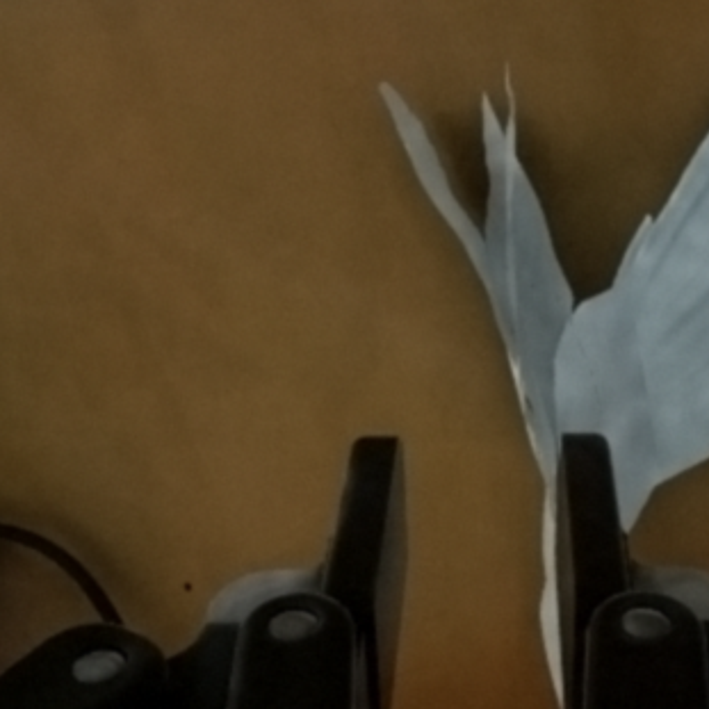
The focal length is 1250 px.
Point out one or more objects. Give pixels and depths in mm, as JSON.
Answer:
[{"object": "black cord", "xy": [99, 602], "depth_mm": 291}]

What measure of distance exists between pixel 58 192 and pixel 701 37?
0.133m

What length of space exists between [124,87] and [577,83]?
8.9 centimetres

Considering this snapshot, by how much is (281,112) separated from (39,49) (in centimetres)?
4.8

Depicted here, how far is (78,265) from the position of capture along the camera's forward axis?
0.271 m

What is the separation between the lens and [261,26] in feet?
0.801

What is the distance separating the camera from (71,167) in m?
0.262

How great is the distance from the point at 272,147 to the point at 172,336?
0.049m

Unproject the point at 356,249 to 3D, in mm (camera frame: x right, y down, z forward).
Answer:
(1, -22, 261)

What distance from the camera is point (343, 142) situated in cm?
25.2

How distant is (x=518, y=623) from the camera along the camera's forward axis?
11.66 inches

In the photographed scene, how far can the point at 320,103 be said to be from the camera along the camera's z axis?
249mm

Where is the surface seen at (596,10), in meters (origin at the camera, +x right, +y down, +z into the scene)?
(0.046, -0.065, 0.233)

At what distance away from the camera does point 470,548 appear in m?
0.289

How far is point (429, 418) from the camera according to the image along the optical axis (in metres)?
0.276
